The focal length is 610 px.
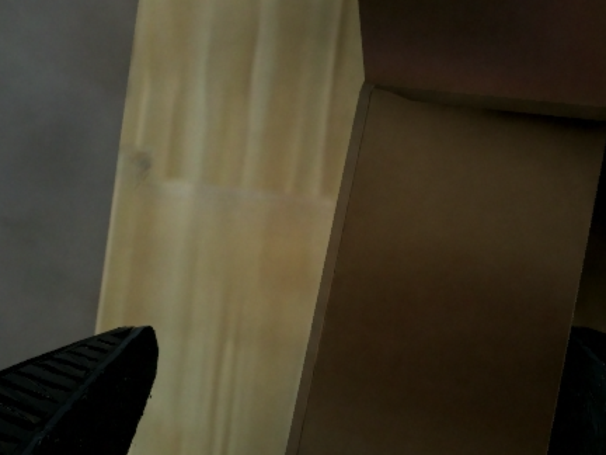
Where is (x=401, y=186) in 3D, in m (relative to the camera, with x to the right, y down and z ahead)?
(0.019, -0.008, 0.116)

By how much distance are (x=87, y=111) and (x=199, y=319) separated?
0.283 metres

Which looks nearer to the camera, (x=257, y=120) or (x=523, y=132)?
(x=523, y=132)

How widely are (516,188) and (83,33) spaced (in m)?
0.456

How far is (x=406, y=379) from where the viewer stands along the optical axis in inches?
4.36

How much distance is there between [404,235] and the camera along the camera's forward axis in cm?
11.4

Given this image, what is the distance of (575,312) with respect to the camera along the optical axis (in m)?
0.202

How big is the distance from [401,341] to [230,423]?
17.1 centimetres

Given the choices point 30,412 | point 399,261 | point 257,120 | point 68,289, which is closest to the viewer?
point 30,412

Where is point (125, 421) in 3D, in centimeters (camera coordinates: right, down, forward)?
(-3.2, 3.5, 11.1)

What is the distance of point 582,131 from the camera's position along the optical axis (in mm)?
110

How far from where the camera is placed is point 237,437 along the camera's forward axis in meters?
0.259

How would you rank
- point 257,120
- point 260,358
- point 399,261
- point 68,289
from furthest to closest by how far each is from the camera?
point 68,289
point 257,120
point 260,358
point 399,261

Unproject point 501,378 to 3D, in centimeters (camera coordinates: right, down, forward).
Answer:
(3.6, 2.8, 10.7)

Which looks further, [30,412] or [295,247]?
[295,247]

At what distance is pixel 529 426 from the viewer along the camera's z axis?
0.344 feet

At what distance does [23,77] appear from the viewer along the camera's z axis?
17.48 inches

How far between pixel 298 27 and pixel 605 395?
0.226 m

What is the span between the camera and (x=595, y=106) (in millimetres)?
104

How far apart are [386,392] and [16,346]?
15.63 inches

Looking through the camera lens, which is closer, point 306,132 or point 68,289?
point 306,132

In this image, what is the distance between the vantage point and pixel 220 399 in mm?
266

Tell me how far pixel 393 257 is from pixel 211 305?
0.571 feet
